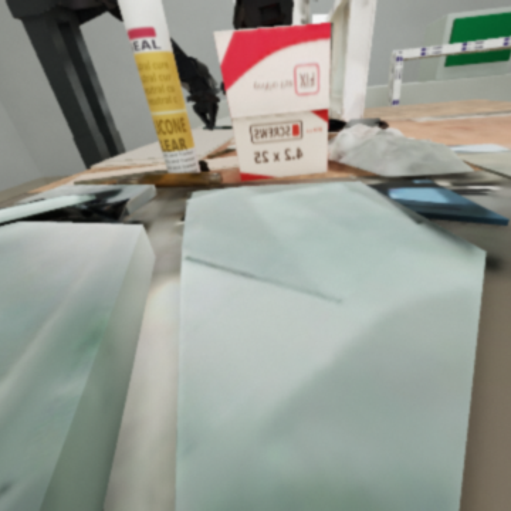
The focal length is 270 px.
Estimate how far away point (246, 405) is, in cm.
9.7
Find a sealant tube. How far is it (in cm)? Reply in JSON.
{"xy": [162, 102], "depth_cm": 35.2}
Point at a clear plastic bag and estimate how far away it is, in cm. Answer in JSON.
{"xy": [362, 142], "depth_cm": 40.3}
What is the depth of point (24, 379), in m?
0.096
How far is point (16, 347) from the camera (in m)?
0.109
